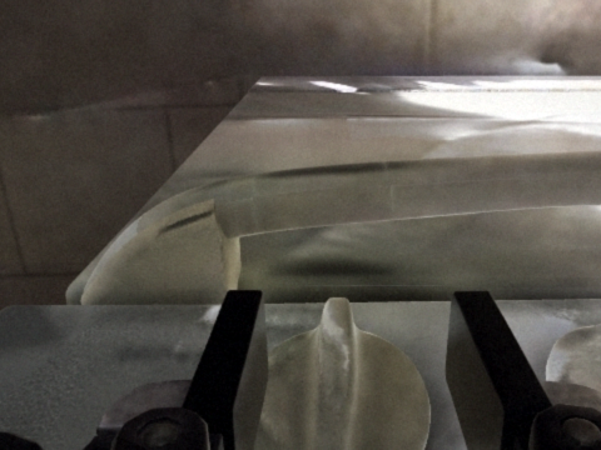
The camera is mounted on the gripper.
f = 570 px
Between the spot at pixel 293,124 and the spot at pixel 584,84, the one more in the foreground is the spot at pixel 293,124.
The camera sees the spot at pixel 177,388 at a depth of 88 mm.
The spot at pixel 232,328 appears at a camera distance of 99 mm.
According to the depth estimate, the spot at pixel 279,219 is 203 mm from the camera.
